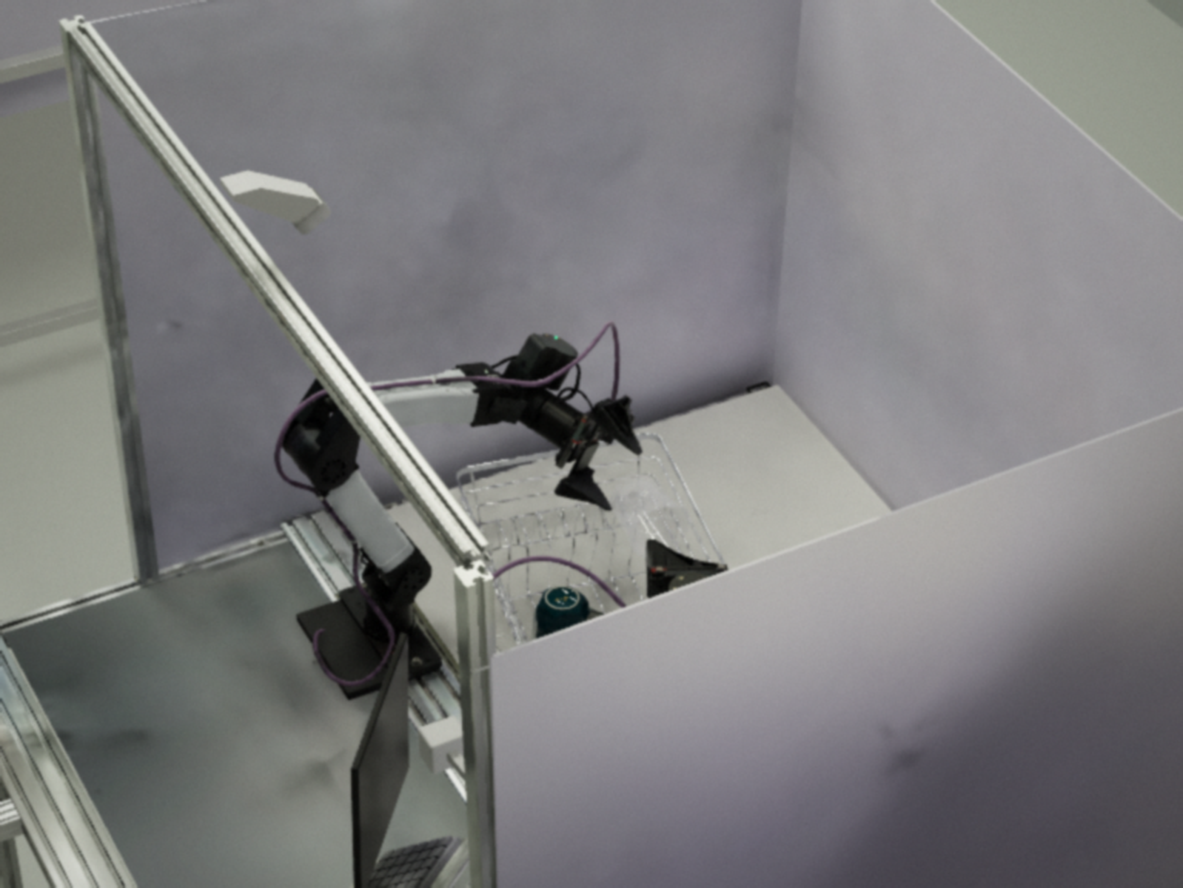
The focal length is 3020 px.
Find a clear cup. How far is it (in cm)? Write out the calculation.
Pixel: (643, 518)
Endpoints: (632, 475), (667, 547)
Size in pixels = √((667 − 632)² + (547 − 475)²) = 80 px
Physical size ≈ 10.5 cm
Distance = focal length × physical size ÷ size in pixels = 3020 × 10.5 ÷ 80 = 396.4 cm
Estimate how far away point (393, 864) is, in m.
3.422
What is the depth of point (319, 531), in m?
4.387
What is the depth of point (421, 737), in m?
3.177
